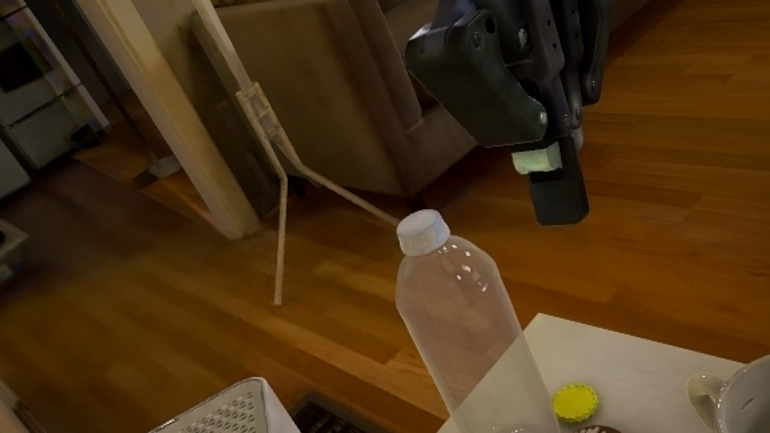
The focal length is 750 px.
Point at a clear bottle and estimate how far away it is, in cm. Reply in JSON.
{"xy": [448, 317], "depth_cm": 41.4}
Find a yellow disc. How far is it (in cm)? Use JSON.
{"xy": [576, 399], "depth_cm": 53.2}
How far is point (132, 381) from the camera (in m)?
2.02
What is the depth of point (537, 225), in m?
1.89
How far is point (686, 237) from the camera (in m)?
1.64
